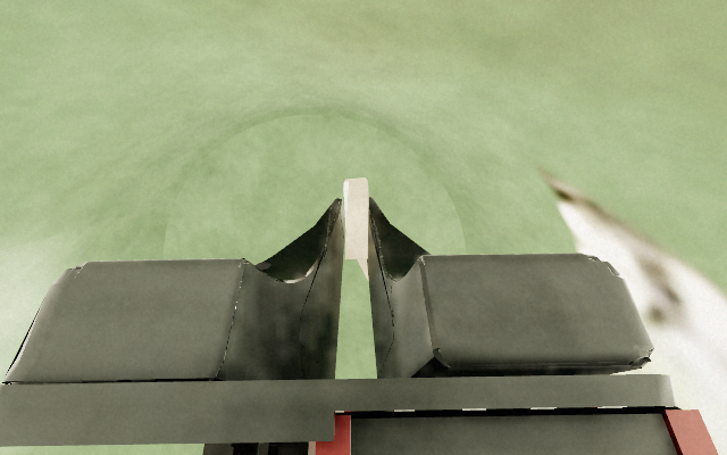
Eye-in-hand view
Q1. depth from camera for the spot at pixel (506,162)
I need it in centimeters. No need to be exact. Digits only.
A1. 12

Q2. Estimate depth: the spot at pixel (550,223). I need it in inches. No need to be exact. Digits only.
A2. 5

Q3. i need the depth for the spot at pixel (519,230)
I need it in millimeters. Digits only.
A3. 142

